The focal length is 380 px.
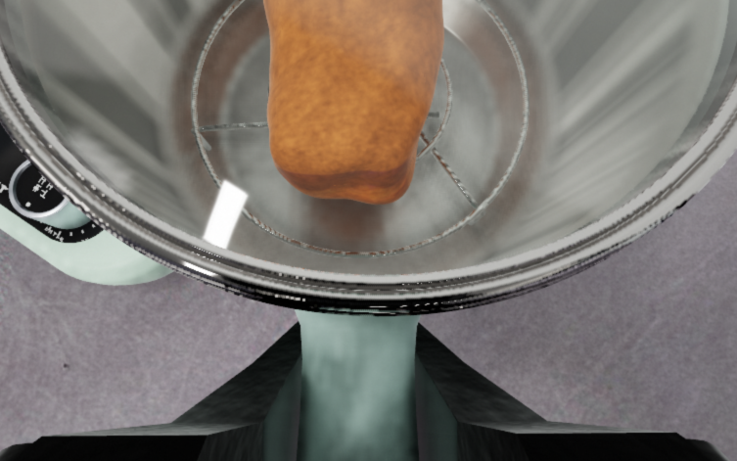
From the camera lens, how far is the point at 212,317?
24.1 centimetres

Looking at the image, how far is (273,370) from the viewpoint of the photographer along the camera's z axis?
85 millimetres

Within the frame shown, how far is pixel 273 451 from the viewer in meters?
0.075

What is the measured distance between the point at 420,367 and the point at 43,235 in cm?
20.8

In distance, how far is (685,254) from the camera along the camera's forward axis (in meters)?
0.255

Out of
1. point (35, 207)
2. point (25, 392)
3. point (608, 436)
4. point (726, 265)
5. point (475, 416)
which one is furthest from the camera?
point (726, 265)

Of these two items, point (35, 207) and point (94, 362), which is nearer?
point (35, 207)

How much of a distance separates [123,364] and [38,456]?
0.227m

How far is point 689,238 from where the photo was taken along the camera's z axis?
0.845 ft

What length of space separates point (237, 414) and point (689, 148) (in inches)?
3.67

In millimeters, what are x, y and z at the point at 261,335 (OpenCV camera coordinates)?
(-68, 67, 239)

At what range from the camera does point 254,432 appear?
66mm

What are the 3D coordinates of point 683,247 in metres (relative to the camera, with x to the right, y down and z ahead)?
(0.205, 0.011, 0.256)

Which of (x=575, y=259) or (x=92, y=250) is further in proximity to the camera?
(x=92, y=250)

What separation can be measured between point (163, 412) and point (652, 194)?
0.871 feet

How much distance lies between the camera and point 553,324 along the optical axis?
24.4 centimetres

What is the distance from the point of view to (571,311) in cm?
24.6

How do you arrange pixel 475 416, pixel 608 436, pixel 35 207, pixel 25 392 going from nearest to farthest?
pixel 608 436, pixel 475 416, pixel 35 207, pixel 25 392

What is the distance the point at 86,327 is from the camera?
9.38 inches

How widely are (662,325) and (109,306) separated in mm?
352

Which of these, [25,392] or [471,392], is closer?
[471,392]

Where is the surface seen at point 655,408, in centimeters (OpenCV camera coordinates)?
(17.4, 10.9, 23.5)

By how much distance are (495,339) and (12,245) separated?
1.054 feet
